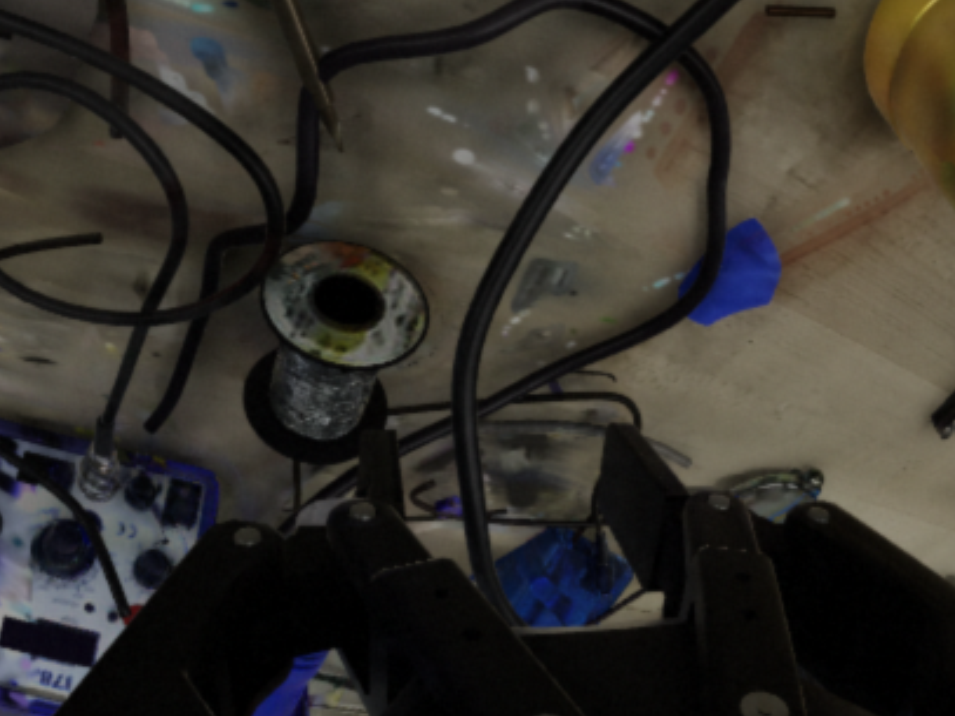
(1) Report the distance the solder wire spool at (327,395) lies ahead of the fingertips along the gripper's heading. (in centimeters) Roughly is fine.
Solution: 7 centimeters.
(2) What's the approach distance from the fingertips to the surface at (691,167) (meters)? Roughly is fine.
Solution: 0.06 meters.
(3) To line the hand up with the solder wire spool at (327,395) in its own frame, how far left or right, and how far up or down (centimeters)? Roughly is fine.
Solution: Left: 4 centimeters; down: 1 centimeter.
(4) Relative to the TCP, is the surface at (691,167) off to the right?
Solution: Yes.
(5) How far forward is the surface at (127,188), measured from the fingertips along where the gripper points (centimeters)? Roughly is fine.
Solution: 8 centimeters.
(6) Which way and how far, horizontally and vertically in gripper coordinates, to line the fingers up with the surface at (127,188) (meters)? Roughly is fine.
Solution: Go 0.10 meters to the left and 0.06 meters up.
